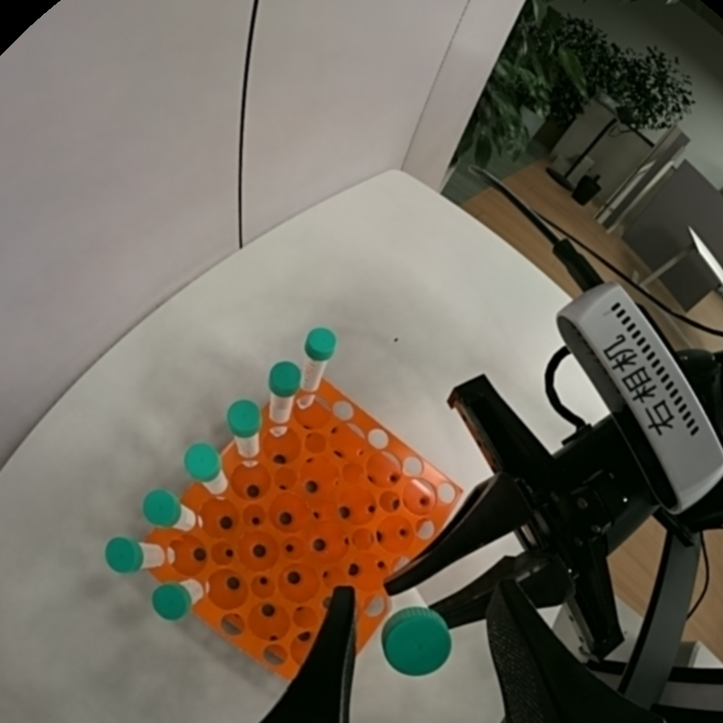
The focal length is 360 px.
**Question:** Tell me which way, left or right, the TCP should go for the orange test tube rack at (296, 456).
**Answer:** Pretty sure it's left.

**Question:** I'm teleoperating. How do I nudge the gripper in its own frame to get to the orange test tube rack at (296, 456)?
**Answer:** Move 8.8 cm left, 6.3 cm down and 19.5 cm forward.

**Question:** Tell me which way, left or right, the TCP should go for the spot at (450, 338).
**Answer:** Pretty sure it's right.

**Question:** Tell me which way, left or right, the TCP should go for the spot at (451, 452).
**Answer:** Pretty sure it's right.

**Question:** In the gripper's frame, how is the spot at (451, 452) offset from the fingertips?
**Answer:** Measured from the fingertips in the gripper's frame, the spot at (451, 452) lies 6.1 cm right, 9.1 cm down and 24.8 cm forward.

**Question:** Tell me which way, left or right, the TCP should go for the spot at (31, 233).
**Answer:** Pretty sure it's left.

